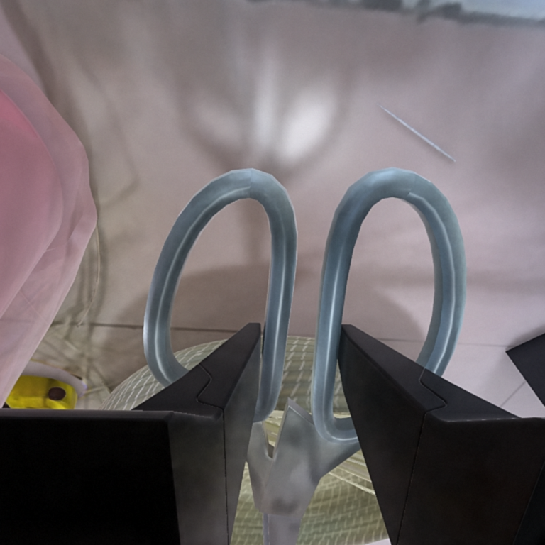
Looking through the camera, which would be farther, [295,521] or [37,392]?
[37,392]

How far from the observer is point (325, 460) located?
0.406ft

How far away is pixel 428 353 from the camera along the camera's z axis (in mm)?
106

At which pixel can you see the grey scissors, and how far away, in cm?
(330, 445), 12.1 cm

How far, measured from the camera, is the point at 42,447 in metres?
0.035

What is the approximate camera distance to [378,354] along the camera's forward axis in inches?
3.21

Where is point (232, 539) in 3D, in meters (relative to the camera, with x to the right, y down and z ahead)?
(-0.050, 0.335, 0.413)

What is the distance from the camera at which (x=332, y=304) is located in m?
0.097

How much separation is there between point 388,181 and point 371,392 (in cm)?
5.2

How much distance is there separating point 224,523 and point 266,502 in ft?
0.271

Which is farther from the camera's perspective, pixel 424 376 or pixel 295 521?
pixel 295 521

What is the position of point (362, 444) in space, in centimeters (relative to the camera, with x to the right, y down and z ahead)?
(2.3, 4.4, 8.4)

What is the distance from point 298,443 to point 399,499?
2.32 inches

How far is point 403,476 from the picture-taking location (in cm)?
6.5

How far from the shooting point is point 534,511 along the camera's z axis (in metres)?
0.038

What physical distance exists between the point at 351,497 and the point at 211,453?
1.556 feet

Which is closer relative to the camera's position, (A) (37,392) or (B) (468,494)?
(B) (468,494)

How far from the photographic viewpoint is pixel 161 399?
2.33 inches
